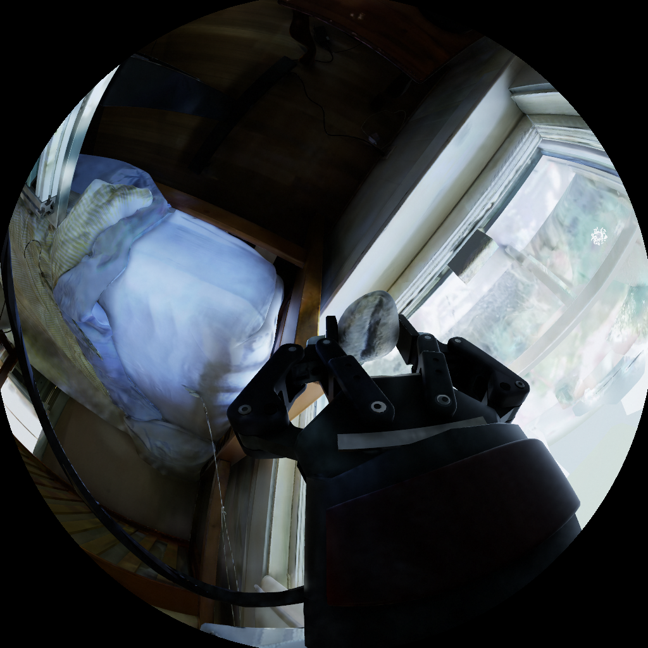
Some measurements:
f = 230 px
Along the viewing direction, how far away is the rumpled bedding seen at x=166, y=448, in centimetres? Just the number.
67.0

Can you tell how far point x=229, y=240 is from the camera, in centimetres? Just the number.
50.5

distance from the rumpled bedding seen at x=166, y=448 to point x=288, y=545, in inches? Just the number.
25.8

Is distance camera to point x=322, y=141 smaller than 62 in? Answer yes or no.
Yes

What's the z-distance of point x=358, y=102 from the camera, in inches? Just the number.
24.2

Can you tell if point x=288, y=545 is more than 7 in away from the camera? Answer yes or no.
Yes

